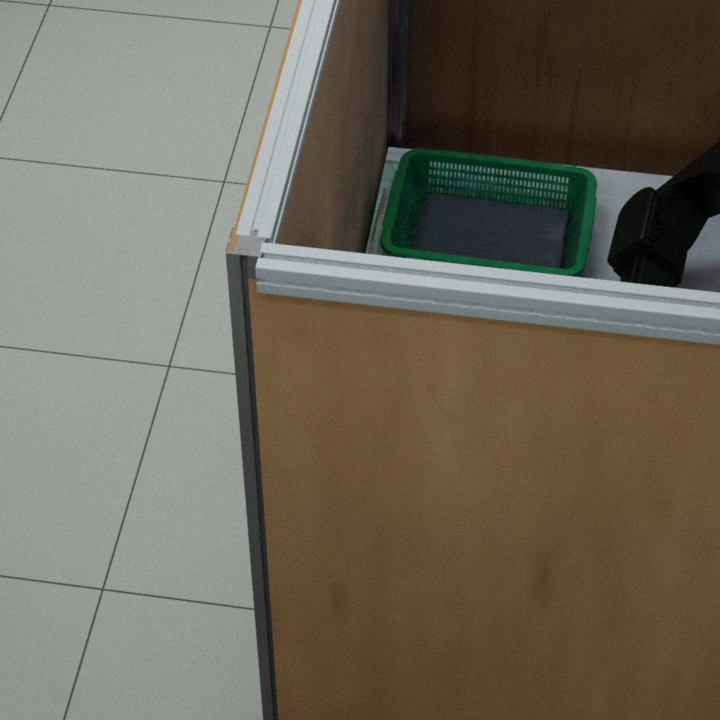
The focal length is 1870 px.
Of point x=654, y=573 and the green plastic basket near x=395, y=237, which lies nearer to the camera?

point x=654, y=573

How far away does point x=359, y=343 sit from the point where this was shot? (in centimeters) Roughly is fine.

~208 cm

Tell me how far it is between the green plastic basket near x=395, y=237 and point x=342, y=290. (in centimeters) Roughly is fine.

~121 cm

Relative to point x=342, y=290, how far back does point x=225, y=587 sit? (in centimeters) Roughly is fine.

~173 cm

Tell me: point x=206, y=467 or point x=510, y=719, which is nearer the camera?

point x=510, y=719

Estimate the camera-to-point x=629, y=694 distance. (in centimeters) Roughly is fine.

~252 cm

